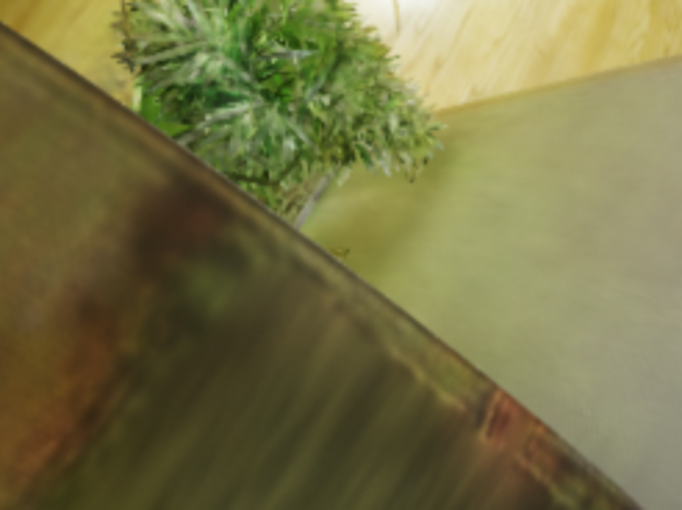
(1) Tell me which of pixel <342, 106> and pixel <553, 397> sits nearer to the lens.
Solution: Pixel <553, 397>.
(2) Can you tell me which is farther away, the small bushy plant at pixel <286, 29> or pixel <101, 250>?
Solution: The small bushy plant at pixel <286, 29>.
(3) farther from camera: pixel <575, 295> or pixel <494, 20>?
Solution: Pixel <494, 20>.
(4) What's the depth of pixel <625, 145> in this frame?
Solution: 40.7 cm.
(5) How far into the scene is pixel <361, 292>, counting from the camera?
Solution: 13.8 cm.
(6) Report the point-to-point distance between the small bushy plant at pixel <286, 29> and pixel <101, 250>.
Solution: 47.8 cm.
